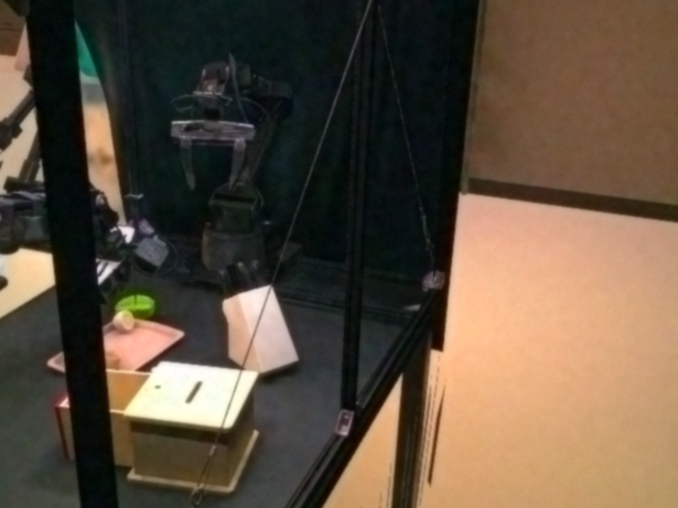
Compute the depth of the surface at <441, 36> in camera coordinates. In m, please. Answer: Around 1.61 m.
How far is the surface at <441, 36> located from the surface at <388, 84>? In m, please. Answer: It comes to 0.14 m.
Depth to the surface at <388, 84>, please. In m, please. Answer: 1.66 m, roughly.
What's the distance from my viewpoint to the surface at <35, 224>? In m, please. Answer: Maybe 1.89 m.
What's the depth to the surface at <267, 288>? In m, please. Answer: 1.41 m, roughly.
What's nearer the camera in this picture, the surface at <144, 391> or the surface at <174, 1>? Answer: It looks like the surface at <144, 391> is nearer.
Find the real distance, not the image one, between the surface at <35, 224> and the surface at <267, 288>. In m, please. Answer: Roughly 0.76 m in a straight line.
